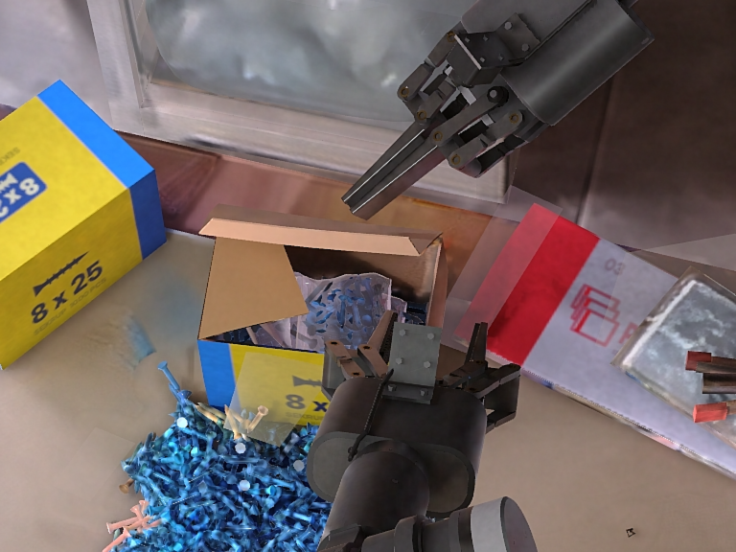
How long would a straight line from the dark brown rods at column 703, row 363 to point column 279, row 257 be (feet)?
Roughly 0.9 feet.
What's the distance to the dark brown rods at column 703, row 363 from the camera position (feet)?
About 5.5 feet from the camera.
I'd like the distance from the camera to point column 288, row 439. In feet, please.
Around 5.5 feet.
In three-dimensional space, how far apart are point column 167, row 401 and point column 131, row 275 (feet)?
Roughly 0.3 feet.
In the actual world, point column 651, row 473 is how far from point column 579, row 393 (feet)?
That's roughly 0.2 feet.
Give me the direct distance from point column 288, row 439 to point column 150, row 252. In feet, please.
Around 0.6 feet, point to point.
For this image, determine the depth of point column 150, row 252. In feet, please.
Its depth is about 5.7 feet.
